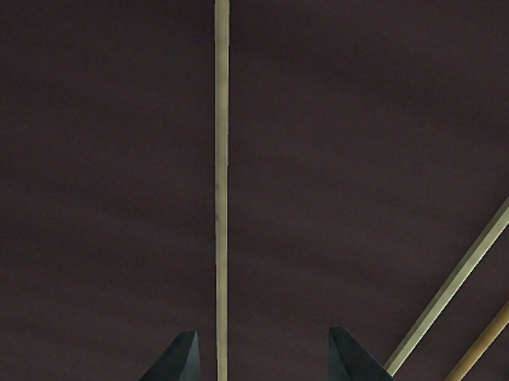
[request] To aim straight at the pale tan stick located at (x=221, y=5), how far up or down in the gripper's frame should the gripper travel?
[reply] up: 63 mm
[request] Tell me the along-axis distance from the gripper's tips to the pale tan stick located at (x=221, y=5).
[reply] 34 mm
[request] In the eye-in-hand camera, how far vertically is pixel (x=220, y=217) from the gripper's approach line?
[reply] up: 7 mm
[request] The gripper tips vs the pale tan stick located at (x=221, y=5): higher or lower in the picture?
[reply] lower
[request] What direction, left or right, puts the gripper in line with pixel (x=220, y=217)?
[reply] left
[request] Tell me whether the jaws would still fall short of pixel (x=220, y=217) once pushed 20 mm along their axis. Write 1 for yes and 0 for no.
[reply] 1
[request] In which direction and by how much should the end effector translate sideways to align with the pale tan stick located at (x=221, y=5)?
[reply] left: 9 mm
